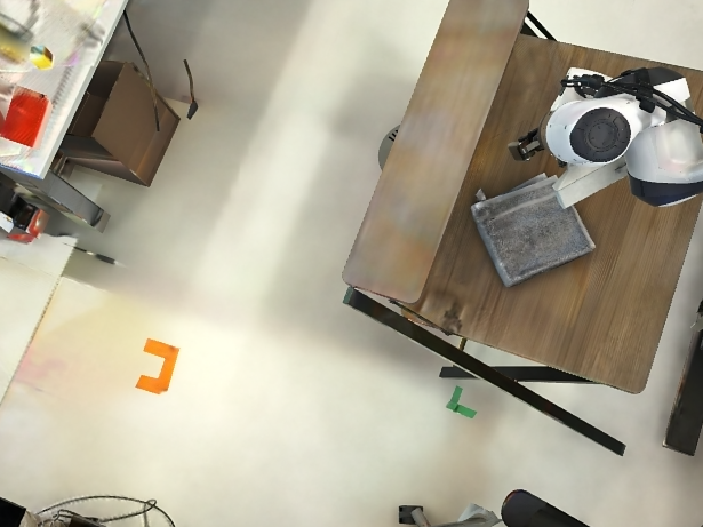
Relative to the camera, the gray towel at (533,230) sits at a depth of 1.44 meters.
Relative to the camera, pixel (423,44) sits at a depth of 2.44 meters.
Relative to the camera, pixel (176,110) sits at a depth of 2.54 meters.
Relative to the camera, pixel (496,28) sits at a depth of 1.46 meters.
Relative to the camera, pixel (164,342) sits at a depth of 2.30 meters.
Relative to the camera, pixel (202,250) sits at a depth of 2.37 meters.
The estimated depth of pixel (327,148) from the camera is 2.40 meters.
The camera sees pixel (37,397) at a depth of 2.33 meters.
